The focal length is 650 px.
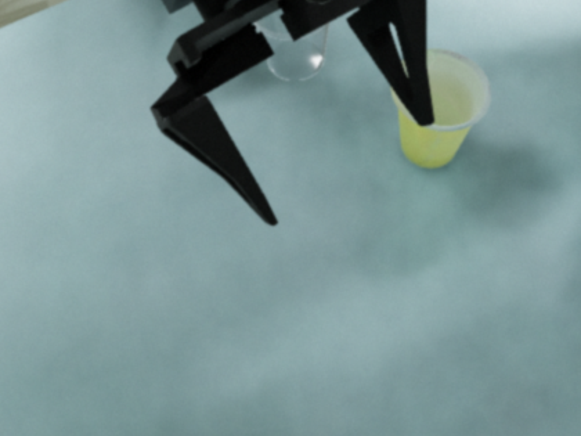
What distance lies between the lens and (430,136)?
1.513 ft

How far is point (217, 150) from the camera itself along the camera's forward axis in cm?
29.2

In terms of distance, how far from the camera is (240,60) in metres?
0.331

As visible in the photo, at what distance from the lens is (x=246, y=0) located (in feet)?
0.929

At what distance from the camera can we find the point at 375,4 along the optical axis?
0.323m

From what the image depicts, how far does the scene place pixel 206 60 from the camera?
1.091ft

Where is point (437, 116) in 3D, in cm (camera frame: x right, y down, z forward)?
(12.3, -8.5, 52.9)

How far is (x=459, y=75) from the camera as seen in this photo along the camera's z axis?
18.83 inches

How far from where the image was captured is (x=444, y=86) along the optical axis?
0.497 metres

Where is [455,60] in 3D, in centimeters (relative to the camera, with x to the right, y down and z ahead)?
(12.5, -12.0, 47.1)

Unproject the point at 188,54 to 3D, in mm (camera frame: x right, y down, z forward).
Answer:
(-46, -73, 281)

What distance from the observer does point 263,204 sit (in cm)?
31.4
